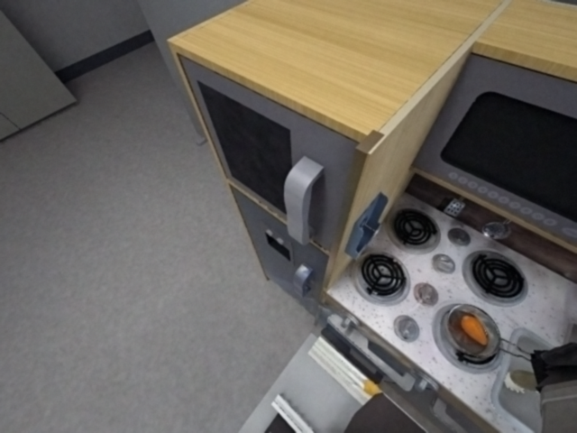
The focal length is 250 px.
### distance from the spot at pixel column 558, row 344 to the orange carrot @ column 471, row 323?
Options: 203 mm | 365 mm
203 mm

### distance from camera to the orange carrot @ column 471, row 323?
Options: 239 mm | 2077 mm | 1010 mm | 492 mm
492 mm

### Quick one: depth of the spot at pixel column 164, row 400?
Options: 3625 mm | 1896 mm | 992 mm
992 mm

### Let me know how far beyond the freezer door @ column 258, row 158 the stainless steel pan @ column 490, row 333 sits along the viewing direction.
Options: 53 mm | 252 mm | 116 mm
116 mm

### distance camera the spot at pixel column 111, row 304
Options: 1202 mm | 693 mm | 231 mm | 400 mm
1202 mm

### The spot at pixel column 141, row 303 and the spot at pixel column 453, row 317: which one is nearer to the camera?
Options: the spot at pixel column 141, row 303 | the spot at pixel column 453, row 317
the spot at pixel column 453, row 317

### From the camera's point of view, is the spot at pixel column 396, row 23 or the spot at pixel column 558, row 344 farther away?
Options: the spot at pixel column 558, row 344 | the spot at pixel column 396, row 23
the spot at pixel column 558, row 344

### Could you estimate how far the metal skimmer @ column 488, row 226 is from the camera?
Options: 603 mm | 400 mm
603 mm

